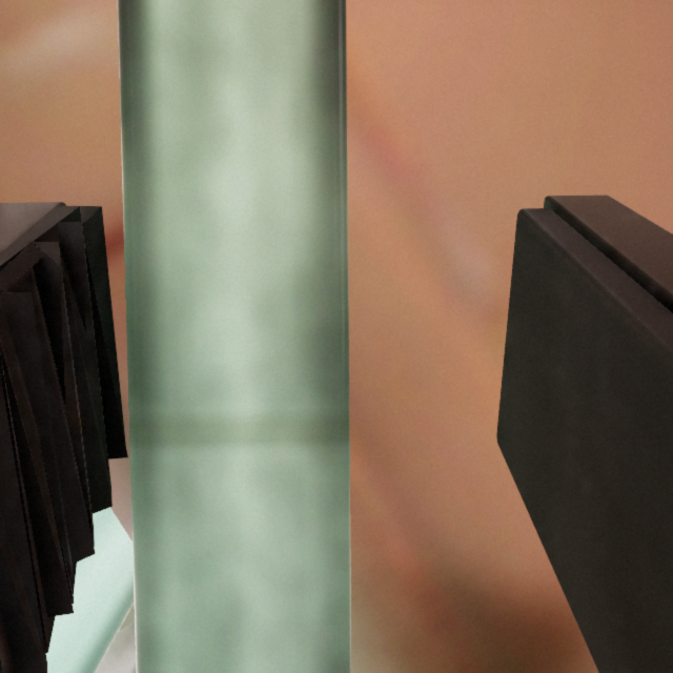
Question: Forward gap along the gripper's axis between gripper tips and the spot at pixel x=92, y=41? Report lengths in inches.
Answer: Around 2.1 inches to go.

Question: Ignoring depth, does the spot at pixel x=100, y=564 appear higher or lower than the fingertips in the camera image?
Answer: In the camera image, the spot at pixel x=100, y=564 appears lower than the fingertips.

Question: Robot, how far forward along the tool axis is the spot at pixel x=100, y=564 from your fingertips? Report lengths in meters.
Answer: That'd be 0.013 meters.

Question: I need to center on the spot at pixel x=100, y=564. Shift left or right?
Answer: Left, no doubt.

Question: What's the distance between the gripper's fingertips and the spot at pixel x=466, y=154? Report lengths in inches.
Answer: I'd put it at 2.1 inches.

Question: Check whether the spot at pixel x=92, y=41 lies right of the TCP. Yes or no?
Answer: No

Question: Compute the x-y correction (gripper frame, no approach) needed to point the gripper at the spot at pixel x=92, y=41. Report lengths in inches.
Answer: You'd move 1.3 inches to the left and 1.0 inches up.

